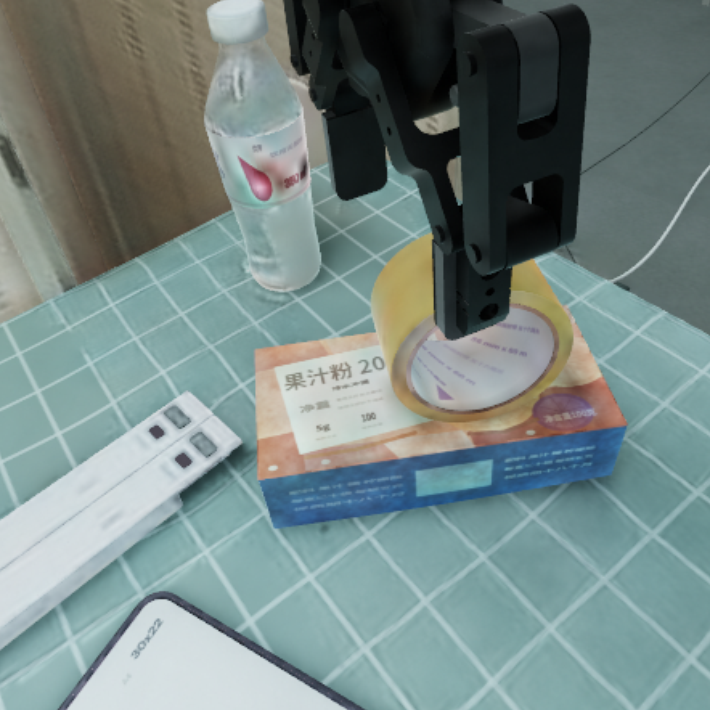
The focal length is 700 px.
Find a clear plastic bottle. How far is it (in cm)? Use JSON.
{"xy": [278, 243], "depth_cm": 51.7}
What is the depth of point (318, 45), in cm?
21.7
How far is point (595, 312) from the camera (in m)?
0.503
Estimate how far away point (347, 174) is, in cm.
27.4
